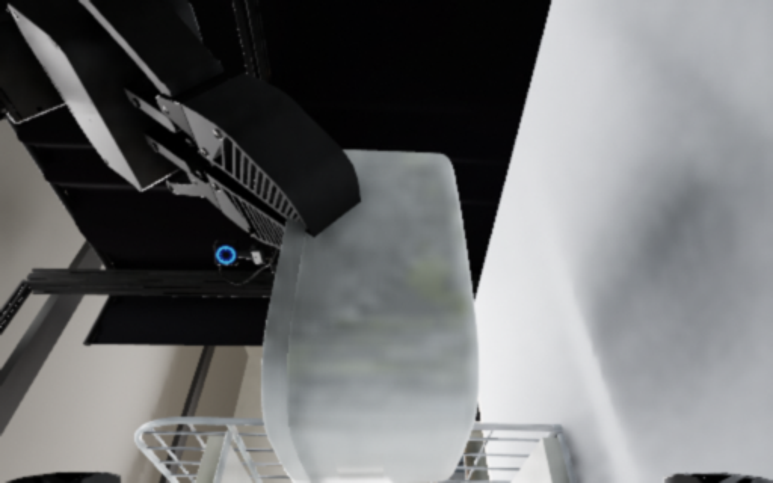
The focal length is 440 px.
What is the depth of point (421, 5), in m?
0.940
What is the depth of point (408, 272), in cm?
13.6
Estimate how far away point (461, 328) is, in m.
0.126
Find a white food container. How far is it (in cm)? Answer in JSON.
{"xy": [391, 278], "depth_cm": 13.5}
